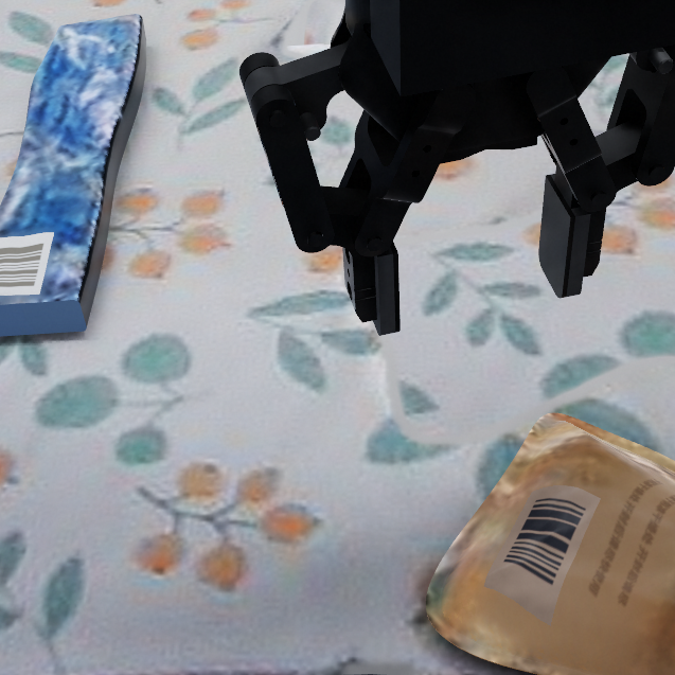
the long blue box camera range ... 0.714 meters.
the long blue box width (real) ... 0.049 meters.
